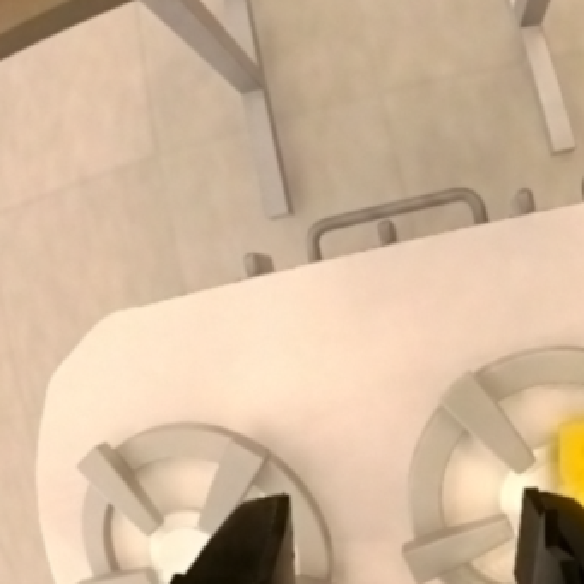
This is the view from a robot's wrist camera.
- Tell me the distance from the viewpoint to the spot at (559, 357). Give it in mm. Number only.
= 241
- Distance of the spot at (184, 374) from camera < 600 millimeters? (Y/N)
= Y
- Depth estimate for the spot at (148, 315), please. Give it in mm. Number only.
= 292
- camera to the spot at (369, 274) distance pls
Give it in mm. Number only.
= 267
